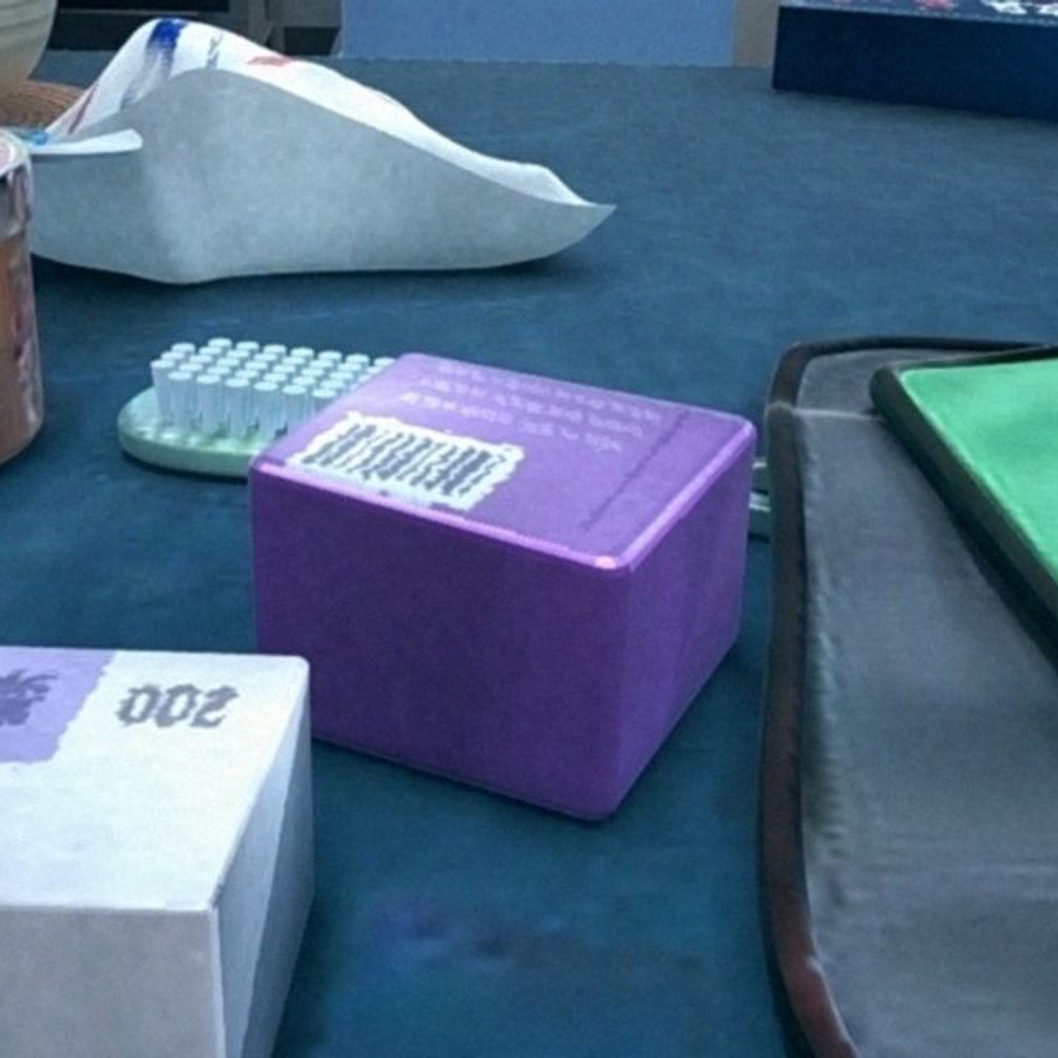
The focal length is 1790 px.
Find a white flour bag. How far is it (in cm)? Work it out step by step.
Pixel: (247, 161)
Edges: (48, 127), (591, 229)
Size in pixels = sqrt((591 - 48)^2 + (229 - 127)^2) = 552 px
True size ≈ 16.4 cm
Depth = focal length * true size / size in pixels = 1790 * 16.4 / 552 = 53.2 cm
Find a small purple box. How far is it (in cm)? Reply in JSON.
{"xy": [554, 617], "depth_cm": 26.4}
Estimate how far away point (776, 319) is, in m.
0.501
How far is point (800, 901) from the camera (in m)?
0.251
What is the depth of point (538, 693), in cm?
27.1
